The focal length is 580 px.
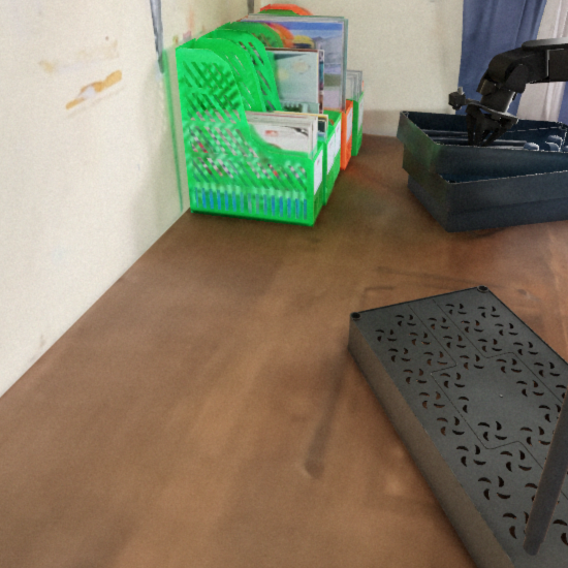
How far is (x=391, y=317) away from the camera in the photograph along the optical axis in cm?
82.3

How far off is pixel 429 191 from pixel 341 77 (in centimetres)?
36.0

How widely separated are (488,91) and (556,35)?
33.4 centimetres

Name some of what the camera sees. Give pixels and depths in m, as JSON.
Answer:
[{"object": "pale books", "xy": [288, 137], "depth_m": 1.067}, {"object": "green file holder", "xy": [247, 37], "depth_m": 1.155}]

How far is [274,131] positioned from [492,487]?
2.317 feet

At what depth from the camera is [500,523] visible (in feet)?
1.885

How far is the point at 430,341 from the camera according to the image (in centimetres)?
78.1

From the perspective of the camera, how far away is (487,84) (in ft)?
3.664

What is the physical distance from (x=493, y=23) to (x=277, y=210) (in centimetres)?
69.3

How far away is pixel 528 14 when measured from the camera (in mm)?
1259

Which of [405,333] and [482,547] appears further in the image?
[405,333]

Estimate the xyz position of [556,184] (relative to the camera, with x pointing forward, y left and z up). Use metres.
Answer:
(1.091, -0.523, 0.193)

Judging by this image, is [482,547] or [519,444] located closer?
[482,547]

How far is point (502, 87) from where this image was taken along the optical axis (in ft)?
3.586

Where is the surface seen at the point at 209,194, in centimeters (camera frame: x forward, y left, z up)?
(117.2, 15.1, 18.5)

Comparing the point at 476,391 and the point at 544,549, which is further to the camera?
the point at 476,391

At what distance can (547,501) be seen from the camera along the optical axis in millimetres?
480

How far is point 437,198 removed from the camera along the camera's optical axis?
3.617 feet
